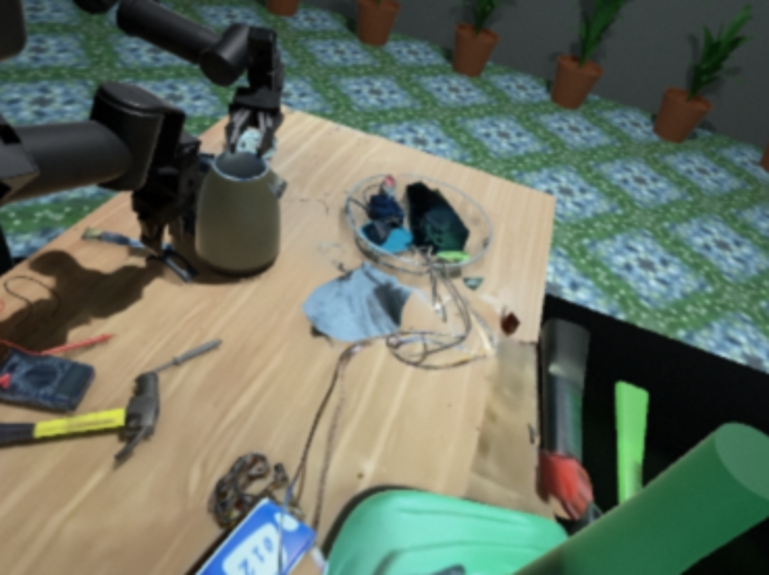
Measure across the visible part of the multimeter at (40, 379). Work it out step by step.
Physical size ≈ 7.0 cm
Endpoints: (36, 404), (46, 355)
Apparent size = √((46 − 36)² + (404 − 355)²) = 50 px
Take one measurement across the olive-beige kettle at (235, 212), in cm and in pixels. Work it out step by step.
Physical size ≈ 22.8 cm
Endpoints: (227, 278), (243, 149)
Apparent size = √((243 − 227)² + (278 − 149)²) = 130 px
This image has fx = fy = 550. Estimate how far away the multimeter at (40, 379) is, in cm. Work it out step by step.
Depth = focal length × physical size / apparent size = 550 × 7.0 / 50 = 77.0 cm
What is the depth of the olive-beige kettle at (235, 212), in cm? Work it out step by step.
Depth = focal length × physical size / apparent size = 550 × 22.8 / 130 = 96.5 cm
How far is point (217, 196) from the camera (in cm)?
88.7
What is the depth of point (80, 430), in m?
0.710
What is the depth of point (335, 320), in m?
0.944
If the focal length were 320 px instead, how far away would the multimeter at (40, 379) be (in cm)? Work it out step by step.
Depth = focal length × physical size / apparent size = 320 × 7.0 / 50 = 44.8 cm
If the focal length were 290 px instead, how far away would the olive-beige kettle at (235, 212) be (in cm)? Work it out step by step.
Depth = focal length × physical size / apparent size = 290 × 22.8 / 130 = 50.9 cm
